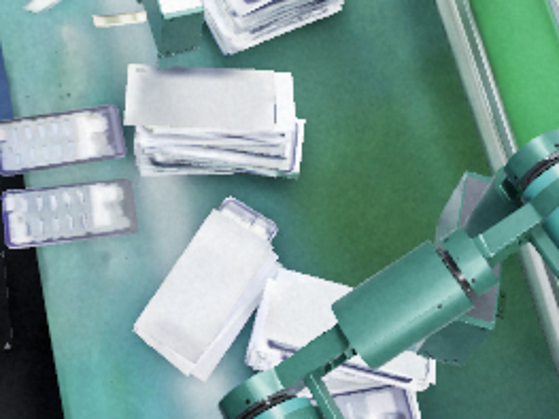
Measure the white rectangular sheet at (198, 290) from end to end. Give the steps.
Physical size ~ 17.7 cm
Opposite edges: (165, 344), (241, 225)
Apparent size = sqrt((241 - 165)**2 + (344 - 225)**2) = 141 px
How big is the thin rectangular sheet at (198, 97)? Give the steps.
Physical size ~ 18.2 cm
Opposite edges: (125, 94), (273, 101)
Apparent size = sqrt((273 - 125)**2 + (101 - 94)**2) = 148 px
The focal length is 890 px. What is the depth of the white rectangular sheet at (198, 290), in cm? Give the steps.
Depth = focal length * physical size / apparent size = 890 * 17.7 / 141 = 111.7 cm
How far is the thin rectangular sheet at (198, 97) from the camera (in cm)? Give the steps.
Depth = focal length * physical size / apparent size = 890 * 18.2 / 148 = 109.4 cm
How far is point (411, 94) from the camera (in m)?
1.252
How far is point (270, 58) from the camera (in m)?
1.240
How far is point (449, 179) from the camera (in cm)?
121.6
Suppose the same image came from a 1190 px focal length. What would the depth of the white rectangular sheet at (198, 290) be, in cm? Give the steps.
Depth = focal length * physical size / apparent size = 1190 * 17.7 / 141 = 149.4 cm
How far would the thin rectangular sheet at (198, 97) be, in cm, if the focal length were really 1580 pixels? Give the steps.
Depth = focal length * physical size / apparent size = 1580 * 18.2 / 148 = 194.3 cm
